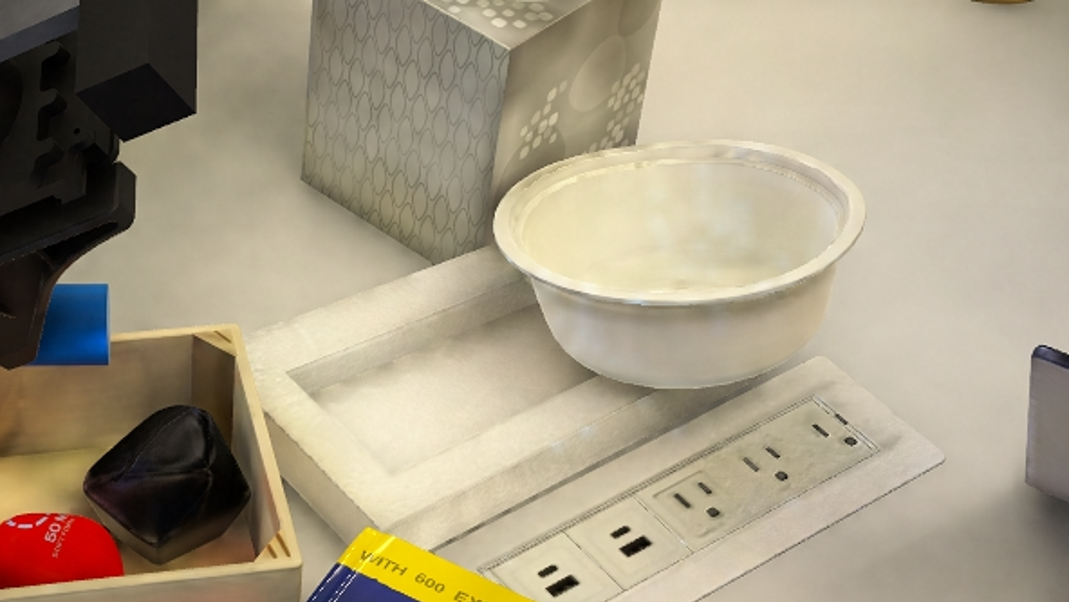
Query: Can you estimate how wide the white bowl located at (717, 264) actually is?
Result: 127 millimeters
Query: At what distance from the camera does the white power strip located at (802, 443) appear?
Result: 964 millimeters
